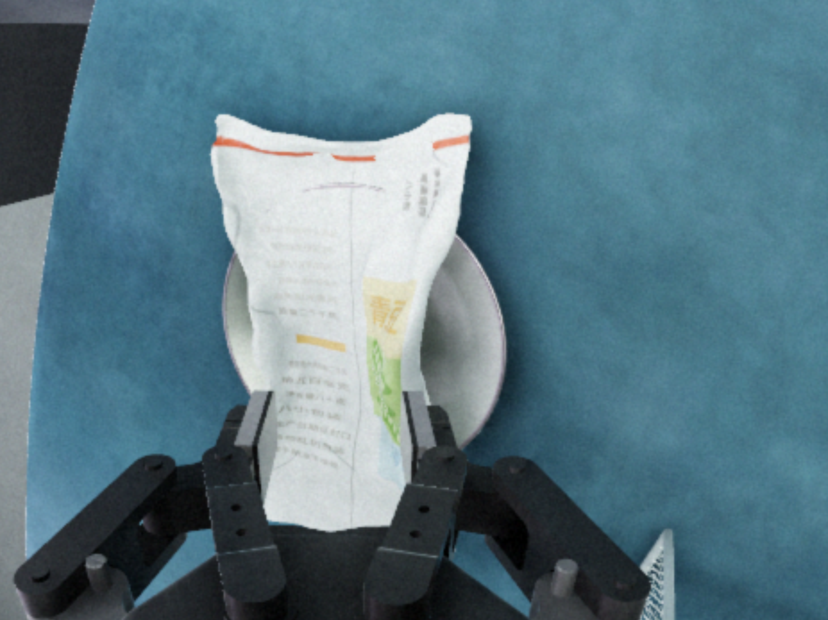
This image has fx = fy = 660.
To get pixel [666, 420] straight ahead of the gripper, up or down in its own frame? down
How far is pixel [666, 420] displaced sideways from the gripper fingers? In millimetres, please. right: 134 millimetres
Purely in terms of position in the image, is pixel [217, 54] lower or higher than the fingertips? higher
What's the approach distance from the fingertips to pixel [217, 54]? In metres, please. ~0.122 metres
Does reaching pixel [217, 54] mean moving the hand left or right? left
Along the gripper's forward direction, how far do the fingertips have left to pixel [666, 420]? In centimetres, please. ~3.4 centimetres
